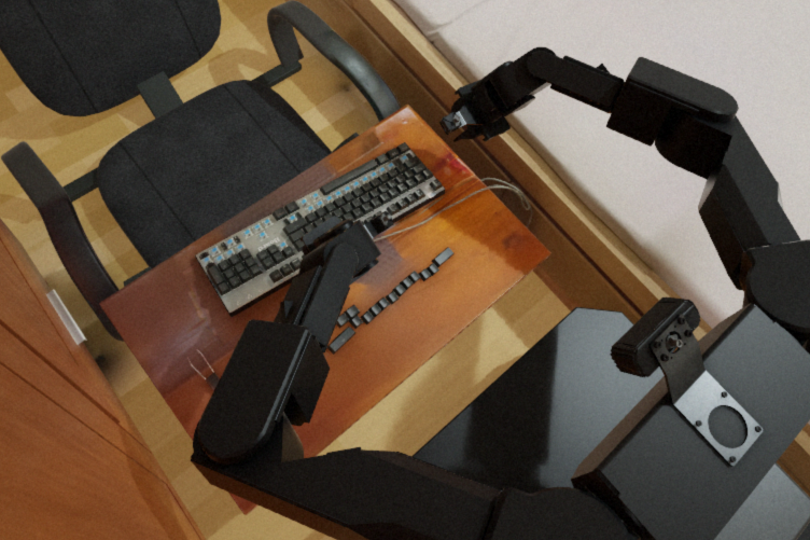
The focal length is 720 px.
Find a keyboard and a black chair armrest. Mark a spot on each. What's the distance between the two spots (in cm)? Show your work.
Keyboard: at (279, 261), depth ≈ 122.6 cm
Black chair armrest: at (284, 26), depth ≈ 168.9 cm
Difference across the image ≈ 50.1 cm
Depth difference = 168.9 - 122.6 = 46.3 cm
Distance = sqrt(difference across the image^2 + depth difference^2) = sqrt(50.1^2 + 46.3^2) = 68.2 cm
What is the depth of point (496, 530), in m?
0.656
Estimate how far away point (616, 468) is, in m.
0.668
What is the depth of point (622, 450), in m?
0.677
